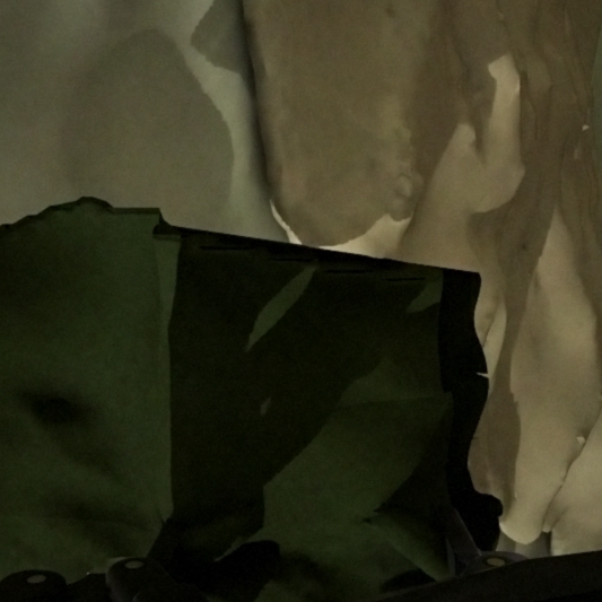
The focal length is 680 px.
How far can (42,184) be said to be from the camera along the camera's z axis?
1.025 ft

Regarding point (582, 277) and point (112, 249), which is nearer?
point (112, 249)

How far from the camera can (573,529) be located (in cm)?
108.6

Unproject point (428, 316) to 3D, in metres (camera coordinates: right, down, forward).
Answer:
(0.037, 0.005, 0.196)

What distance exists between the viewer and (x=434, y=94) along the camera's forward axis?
0.515m

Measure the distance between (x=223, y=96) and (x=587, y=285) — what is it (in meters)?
0.715

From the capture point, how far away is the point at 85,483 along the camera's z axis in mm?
210

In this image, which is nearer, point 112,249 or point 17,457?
point 112,249

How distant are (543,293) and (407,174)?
493mm

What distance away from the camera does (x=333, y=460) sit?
174 mm

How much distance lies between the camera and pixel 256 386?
17.3 cm

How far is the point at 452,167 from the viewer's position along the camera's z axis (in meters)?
0.571

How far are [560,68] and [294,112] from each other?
55.4cm

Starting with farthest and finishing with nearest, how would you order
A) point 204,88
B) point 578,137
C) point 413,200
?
point 578,137
point 413,200
point 204,88

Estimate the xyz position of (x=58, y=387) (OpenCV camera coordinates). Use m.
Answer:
(-0.076, 0.027, 0.213)

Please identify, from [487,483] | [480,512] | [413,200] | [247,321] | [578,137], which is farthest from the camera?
[578,137]

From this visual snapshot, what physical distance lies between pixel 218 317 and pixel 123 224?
1.30 inches

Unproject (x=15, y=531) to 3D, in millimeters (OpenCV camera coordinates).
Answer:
(-89, 72, 213)

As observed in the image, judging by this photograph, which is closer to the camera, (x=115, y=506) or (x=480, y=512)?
(x=115, y=506)

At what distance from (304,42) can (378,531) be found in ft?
1.100

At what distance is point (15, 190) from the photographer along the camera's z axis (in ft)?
0.991

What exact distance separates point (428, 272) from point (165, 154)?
0.236 meters

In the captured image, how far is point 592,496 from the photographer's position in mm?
1048
